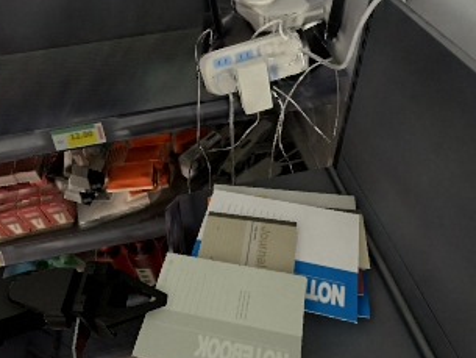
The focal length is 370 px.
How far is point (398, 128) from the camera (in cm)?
47.9
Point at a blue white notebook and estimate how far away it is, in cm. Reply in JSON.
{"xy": [337, 272], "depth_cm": 53.8}
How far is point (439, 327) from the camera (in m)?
0.471
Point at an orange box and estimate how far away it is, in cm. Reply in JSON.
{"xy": [122, 179], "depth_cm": 85.0}
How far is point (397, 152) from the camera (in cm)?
49.3
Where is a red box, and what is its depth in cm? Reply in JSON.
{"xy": [60, 213], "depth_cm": 84.4}
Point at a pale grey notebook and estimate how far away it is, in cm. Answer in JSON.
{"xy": [198, 313], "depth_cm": 47.4}
